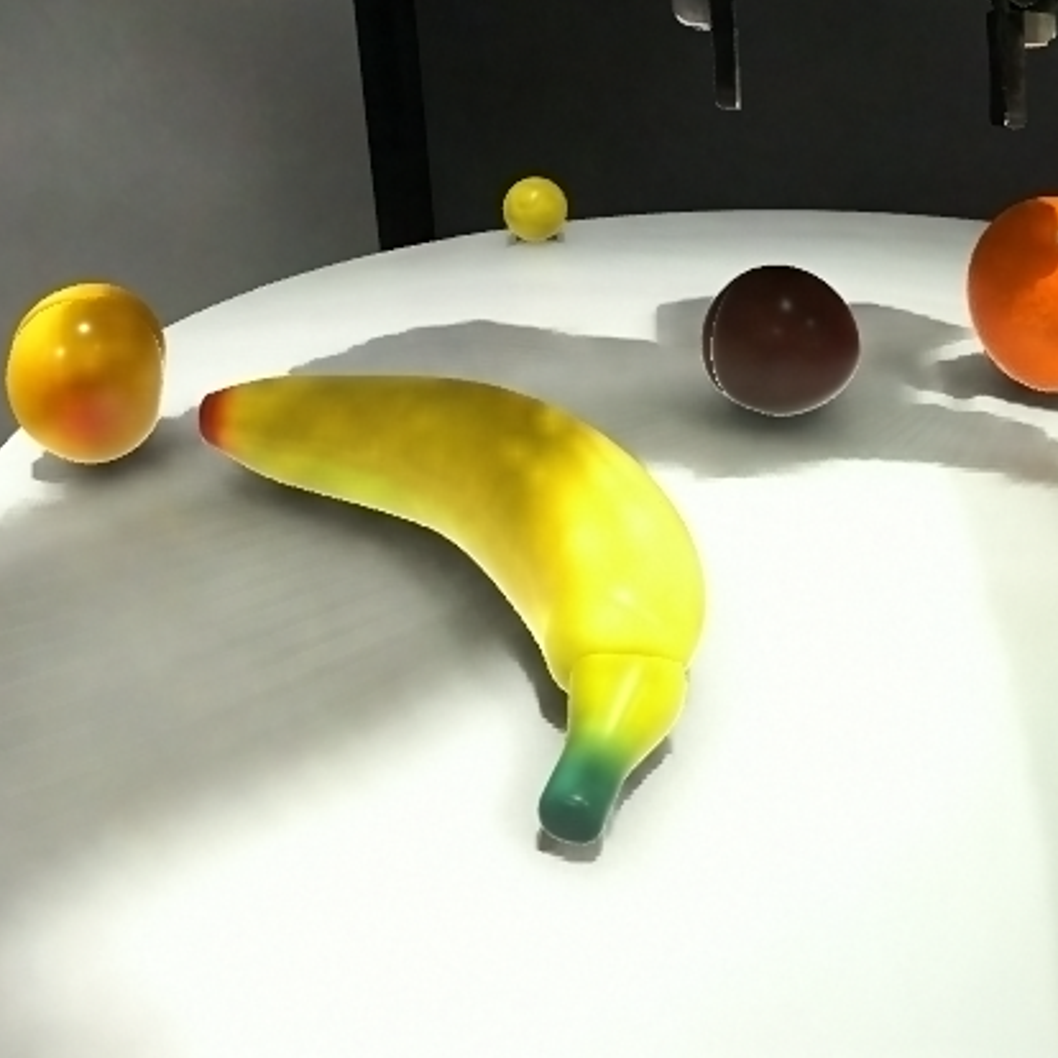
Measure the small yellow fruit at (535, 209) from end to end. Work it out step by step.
True span ≈ 5.3 cm
Edges: (535, 176), (535, 240)
Apparent span = 240 − 176 = 64 px
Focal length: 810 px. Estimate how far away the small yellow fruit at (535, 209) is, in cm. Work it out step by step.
Depth = focal length × true span / apparent span = 810 × 5.3 / 64 = 67.1 cm
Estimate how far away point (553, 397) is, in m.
0.284
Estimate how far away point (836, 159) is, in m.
0.919
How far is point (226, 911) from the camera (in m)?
0.097
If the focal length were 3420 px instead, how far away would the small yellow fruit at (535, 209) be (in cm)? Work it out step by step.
Depth = focal length × true span / apparent span = 3420 × 5.3 / 64 = 283.2 cm
